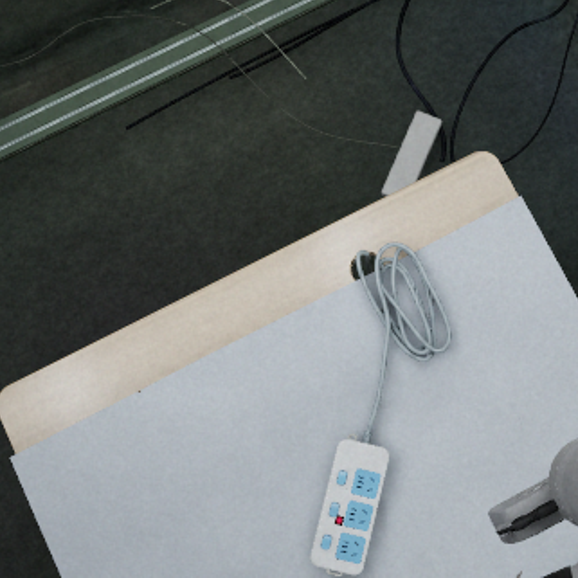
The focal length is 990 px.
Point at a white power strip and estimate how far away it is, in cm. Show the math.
Location: (339, 512)
Edge pixels: (326, 497), (375, 509)
Size in pixels = sqrt((375 - 326)^2 + (509 - 497)^2) = 50 px
True size: about 6.8 cm
Depth = focal length * true size / size in pixels = 990 * 6.8 / 50 = 134.6 cm
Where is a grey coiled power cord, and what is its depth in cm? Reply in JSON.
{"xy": [420, 350], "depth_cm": 138.3}
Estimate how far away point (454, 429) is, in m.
1.373
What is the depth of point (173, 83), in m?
2.148
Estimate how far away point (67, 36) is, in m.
2.167
